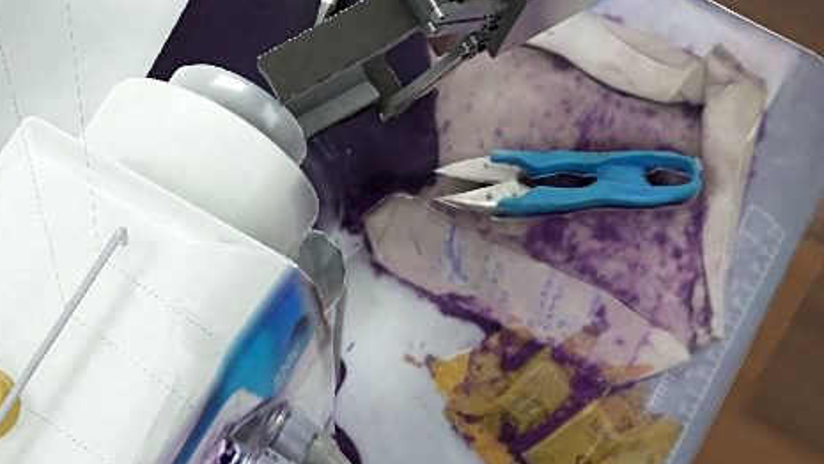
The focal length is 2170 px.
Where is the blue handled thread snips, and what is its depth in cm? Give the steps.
Position in the image: (628, 190)
Edges: (567, 150), (567, 214)
Apparent span = 214 - 150 = 64 px
True span ≈ 3.0 cm
Distance = focal length * true span / apparent span = 2170 * 3.0 / 64 = 101.7 cm
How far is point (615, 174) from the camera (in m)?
1.014
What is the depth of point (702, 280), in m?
1.005
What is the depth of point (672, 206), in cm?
101.4
